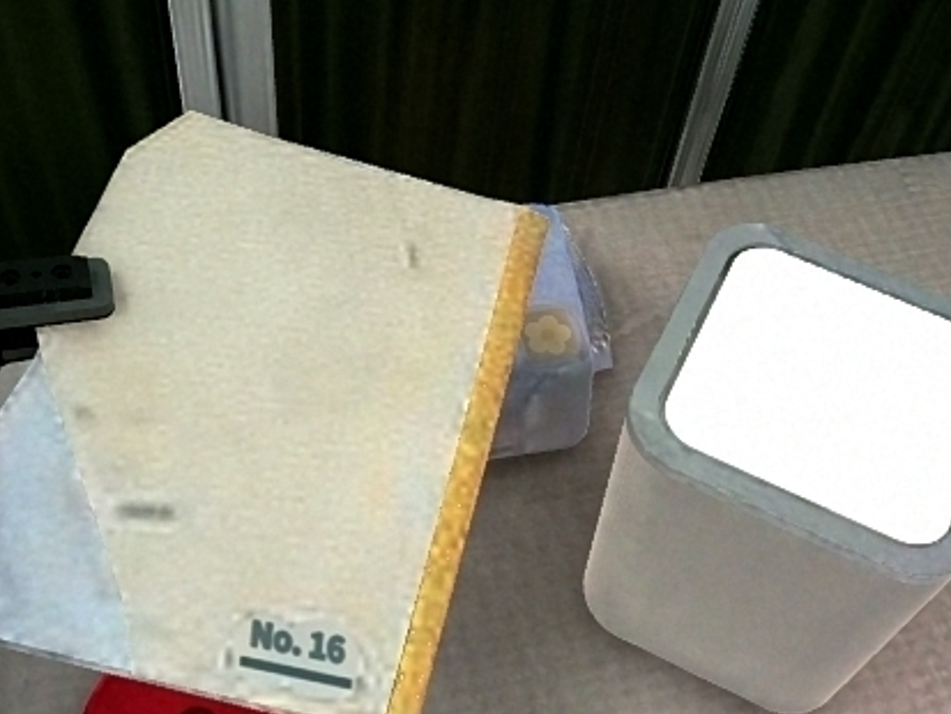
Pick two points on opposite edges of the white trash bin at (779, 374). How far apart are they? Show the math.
Actual size: about 20.2 cm
Edge pixels: (717, 684), (886, 272)
Apparent size = sqrt((886 - 717)^2 + (684 - 272)^2) = 445 px
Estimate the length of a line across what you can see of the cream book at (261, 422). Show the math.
Actual size: about 14.9 cm
Edge pixels: (32, 362), (481, 480)
Apparent size = sqrt((481 - 32)^2 + (480 - 362)^2) = 464 px
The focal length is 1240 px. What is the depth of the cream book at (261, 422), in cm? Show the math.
Distance = focal length * actual size / apparent size = 1240 * 14.9 / 464 = 39.8 cm
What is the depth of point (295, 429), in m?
0.40
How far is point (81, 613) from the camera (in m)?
0.35
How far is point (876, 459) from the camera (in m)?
0.48
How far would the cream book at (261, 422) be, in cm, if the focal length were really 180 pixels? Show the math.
Distance = focal length * actual size / apparent size = 180 * 14.9 / 464 = 5.8 cm
